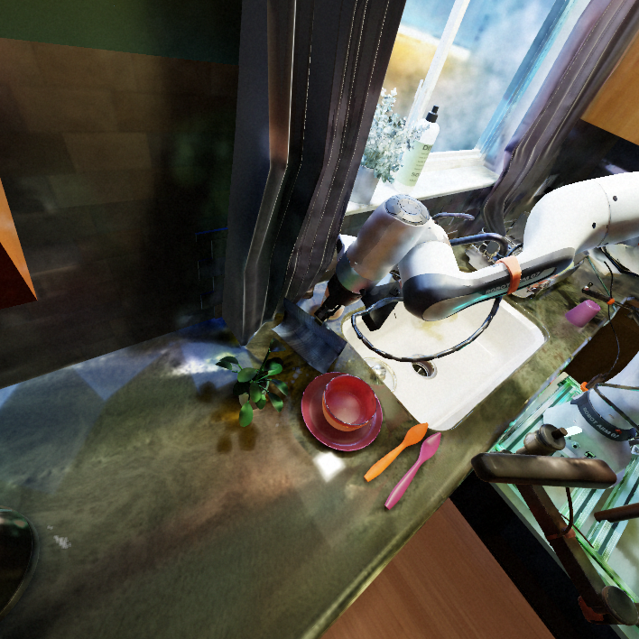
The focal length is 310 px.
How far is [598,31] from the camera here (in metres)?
0.87

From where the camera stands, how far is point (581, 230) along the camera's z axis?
0.47m

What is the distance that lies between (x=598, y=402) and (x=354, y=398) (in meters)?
0.61

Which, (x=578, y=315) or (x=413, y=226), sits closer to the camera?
(x=413, y=226)

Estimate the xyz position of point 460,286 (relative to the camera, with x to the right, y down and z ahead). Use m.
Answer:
(0.218, -0.051, 0.479)

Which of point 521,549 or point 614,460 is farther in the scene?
point 521,549

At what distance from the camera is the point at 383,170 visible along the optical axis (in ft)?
2.41

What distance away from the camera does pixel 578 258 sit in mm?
1244

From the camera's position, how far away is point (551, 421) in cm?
86.5

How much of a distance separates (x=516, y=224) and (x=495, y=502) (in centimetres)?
116.9

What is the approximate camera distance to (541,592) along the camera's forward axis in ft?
3.11

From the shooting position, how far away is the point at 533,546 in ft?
3.33

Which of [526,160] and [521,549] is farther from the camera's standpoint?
[526,160]

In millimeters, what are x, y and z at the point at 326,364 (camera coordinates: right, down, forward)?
(19, 114, 795)

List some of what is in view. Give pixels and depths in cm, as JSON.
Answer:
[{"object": "bowl", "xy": [344, 395], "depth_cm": 72.6}, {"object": "drape", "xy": [603, 38], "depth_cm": 91.2}, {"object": "pink utensil", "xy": [431, 445], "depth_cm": 70.3}, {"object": "potted plant", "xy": [384, 133], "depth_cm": 69.9}]

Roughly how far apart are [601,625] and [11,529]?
149.2cm

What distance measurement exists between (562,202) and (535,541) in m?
1.13

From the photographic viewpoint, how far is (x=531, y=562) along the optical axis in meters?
0.98
